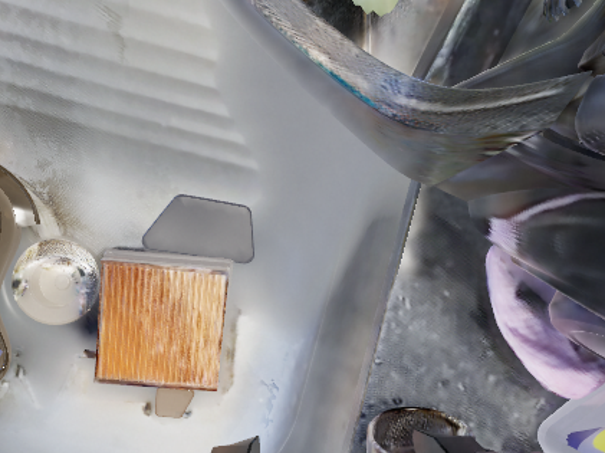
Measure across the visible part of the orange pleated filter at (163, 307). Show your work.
True span ~ 16.9 cm
Edges: (141, 386), (195, 195)
Span in the image = sqrt((195 - 141)**2 + (386 - 195)**2) = 198 px
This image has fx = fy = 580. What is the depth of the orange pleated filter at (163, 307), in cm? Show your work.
Depth = focal length * true span / span in the image = 580 * 16.9 / 198 = 49.5 cm
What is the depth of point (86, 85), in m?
0.450
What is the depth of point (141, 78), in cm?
43.5
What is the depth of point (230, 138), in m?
0.470
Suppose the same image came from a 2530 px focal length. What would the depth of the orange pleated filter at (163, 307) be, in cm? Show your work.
Depth = focal length * true span / span in the image = 2530 * 16.9 / 198 = 215.9 cm
